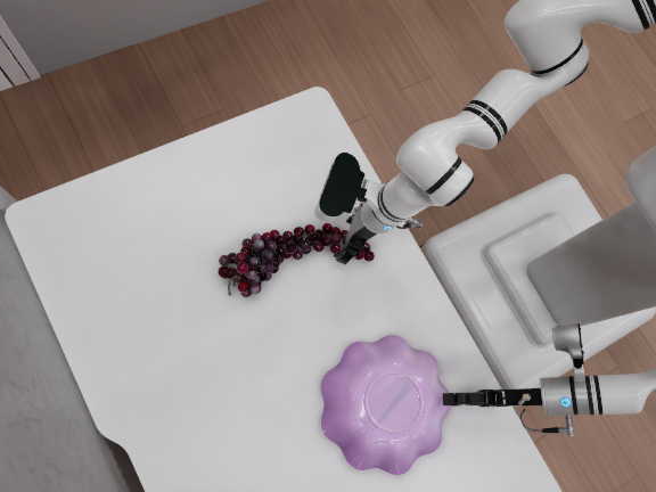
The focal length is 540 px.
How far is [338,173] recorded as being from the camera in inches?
29.14

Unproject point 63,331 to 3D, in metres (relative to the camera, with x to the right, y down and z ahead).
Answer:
(-0.412, 0.134, 0.880)

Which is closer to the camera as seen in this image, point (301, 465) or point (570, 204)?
point (301, 465)

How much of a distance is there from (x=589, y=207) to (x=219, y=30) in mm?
1367

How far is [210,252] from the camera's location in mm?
943

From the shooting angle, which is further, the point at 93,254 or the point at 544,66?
the point at 93,254

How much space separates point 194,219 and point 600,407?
28.09 inches

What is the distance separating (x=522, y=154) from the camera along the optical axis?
1933mm

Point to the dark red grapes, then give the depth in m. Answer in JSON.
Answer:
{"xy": [256, 272], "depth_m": 0.892}

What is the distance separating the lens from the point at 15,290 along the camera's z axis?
0.814 meters

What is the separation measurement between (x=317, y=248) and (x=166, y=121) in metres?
1.077

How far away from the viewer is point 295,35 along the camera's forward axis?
1960 millimetres

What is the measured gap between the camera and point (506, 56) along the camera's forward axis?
205.0cm

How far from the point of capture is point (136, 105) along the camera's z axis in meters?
1.810

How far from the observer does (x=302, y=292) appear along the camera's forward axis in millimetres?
941

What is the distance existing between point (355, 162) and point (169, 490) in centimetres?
56.1

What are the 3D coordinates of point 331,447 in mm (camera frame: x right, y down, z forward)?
(7, 322, 874)
